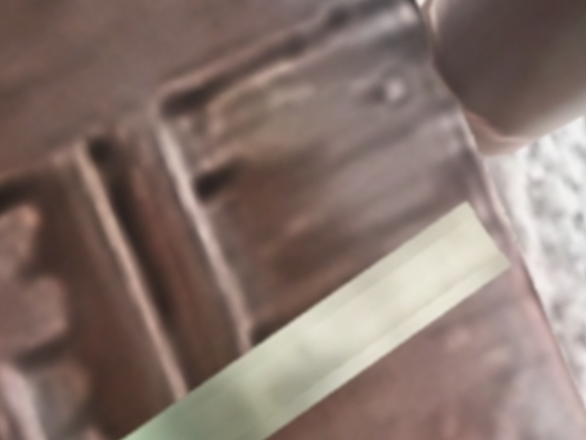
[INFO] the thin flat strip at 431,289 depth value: 0.133 m.
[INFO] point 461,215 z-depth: 0.133 m.
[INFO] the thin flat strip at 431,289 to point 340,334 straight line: 0.010 m.
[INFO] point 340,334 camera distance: 0.133 m.
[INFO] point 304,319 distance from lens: 0.132 m.
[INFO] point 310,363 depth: 0.132 m.
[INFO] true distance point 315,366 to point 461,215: 0.022 m.
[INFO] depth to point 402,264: 0.132 m.
